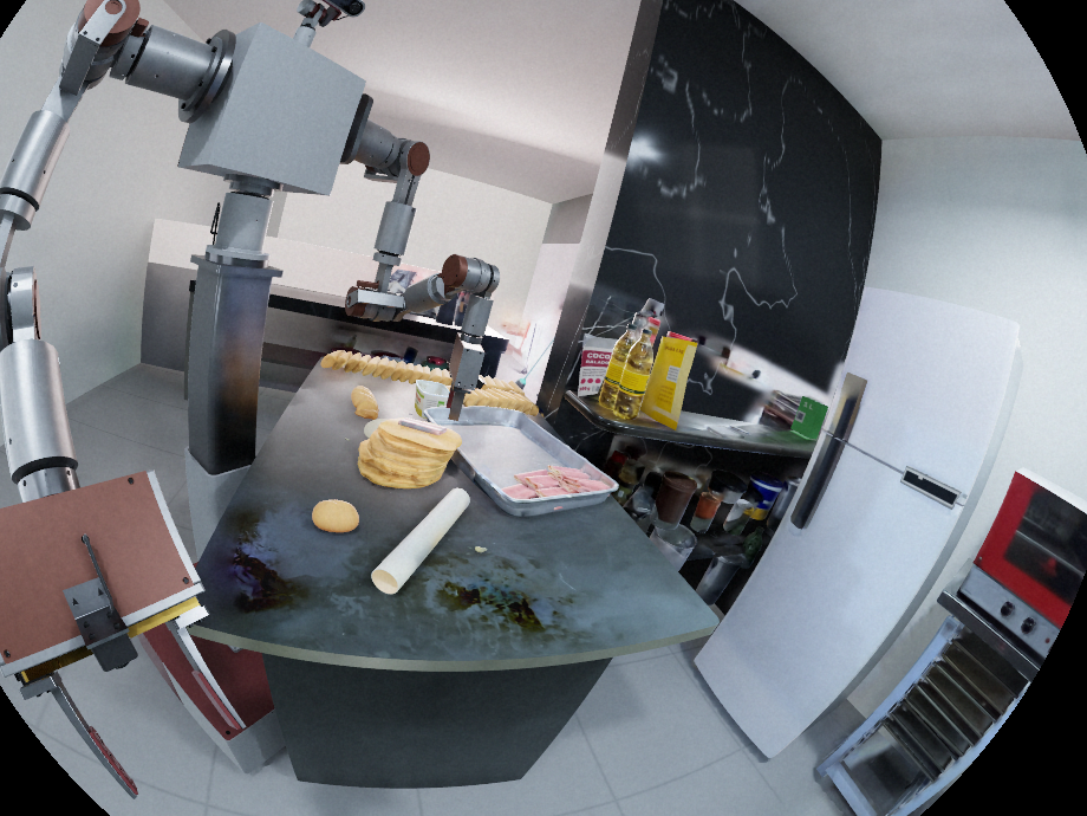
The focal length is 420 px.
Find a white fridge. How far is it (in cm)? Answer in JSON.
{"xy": [864, 519], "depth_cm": 93.1}
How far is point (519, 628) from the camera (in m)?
0.493
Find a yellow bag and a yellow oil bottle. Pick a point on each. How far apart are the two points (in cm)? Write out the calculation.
Yellow bag: pixel (671, 353), depth ≈ 121.6 cm
Yellow oil bottle: pixel (631, 402), depth ≈ 118.0 cm
Gap across the image ≈ 20.1 cm
Depth gap = 121.6 − 118.0 = 3.6 cm
Distance = √(gap across the image² + depth gap²) = √(20.1² + 3.6²) = 20.4 cm
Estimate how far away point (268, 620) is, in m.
0.372
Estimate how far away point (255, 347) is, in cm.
71.6
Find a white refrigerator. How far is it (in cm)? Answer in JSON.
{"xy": [929, 383], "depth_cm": 80.9}
